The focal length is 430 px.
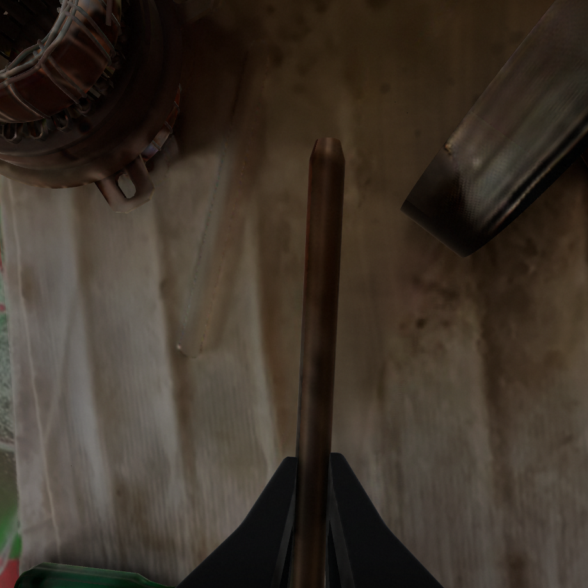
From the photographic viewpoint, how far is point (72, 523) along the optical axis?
23.3 cm

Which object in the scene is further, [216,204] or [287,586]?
[216,204]

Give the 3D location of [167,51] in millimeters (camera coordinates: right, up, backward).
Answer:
(-52, 99, -179)

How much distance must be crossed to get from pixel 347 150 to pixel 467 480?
16.7cm

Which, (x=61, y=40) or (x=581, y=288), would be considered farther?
(x=581, y=288)

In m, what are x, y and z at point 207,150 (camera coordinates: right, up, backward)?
(-0.044, 0.073, -0.220)

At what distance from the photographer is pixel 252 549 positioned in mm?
66

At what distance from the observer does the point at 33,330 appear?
236 mm

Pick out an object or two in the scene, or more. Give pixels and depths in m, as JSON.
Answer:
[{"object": "brown motor stator", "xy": [484, 196], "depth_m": 0.125}]

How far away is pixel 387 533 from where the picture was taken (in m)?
0.07

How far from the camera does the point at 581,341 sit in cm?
19.3

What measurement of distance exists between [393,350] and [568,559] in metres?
0.12

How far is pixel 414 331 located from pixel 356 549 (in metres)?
0.15

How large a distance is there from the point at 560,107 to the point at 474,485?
0.544ft

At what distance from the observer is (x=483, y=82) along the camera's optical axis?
0.652 ft

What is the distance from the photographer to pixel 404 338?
0.672ft

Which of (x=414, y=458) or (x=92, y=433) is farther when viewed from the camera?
(x=92, y=433)

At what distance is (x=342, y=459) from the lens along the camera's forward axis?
9.9 cm
